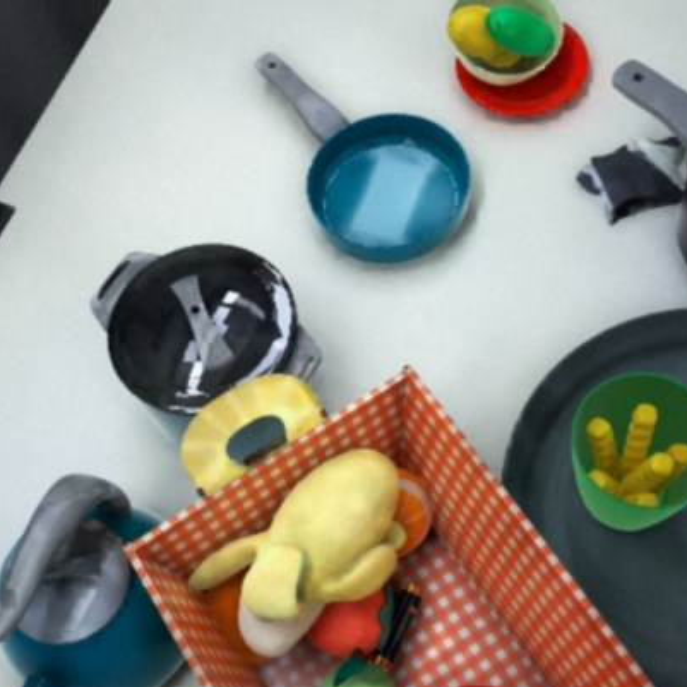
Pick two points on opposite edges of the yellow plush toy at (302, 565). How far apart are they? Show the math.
Physical span ≈ 11.1 cm
Opposite edges: (238, 619), (400, 484)
Span in the image = √((400 - 238)² + (619 - 484)²) = 211 px
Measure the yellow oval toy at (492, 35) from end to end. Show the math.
Physical span ≈ 7.8 cm
Opposite edges: (447, 35), (554, 35)
Span in the image = 554 - 447 = 107 px
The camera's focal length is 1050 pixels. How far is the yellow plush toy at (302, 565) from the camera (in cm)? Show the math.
Depth = focal length × physical span / span in the image = 1050 × 11.1 / 211 = 55.2 cm
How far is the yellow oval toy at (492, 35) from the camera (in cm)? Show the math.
Depth = focal length × physical span / span in the image = 1050 × 7.8 / 107 = 76.5 cm
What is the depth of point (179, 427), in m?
0.616
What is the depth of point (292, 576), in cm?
52.0
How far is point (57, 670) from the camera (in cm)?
56.1
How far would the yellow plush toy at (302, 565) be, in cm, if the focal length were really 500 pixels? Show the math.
Depth = focal length × physical span / span in the image = 500 × 11.1 / 211 = 26.3 cm
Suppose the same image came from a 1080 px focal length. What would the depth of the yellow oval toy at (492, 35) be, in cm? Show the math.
Depth = focal length × physical span / span in the image = 1080 × 7.8 / 107 = 78.7 cm
